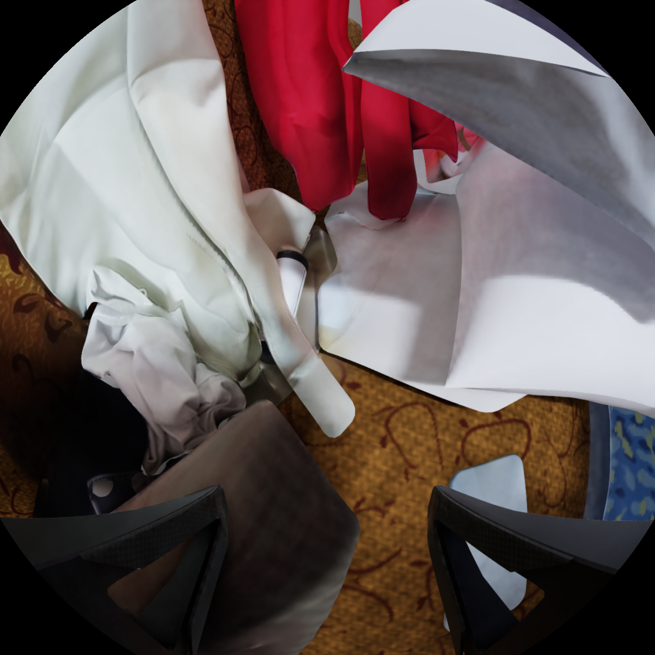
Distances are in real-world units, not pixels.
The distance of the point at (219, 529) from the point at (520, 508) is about 224 millimetres.
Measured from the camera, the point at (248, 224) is 177 millimetres away.
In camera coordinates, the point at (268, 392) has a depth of 231 millimetres.
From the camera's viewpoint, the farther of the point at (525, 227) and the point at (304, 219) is the point at (304, 219).
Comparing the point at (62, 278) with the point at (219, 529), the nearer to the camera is the point at (219, 529).
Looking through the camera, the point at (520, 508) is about 136 millimetres away.
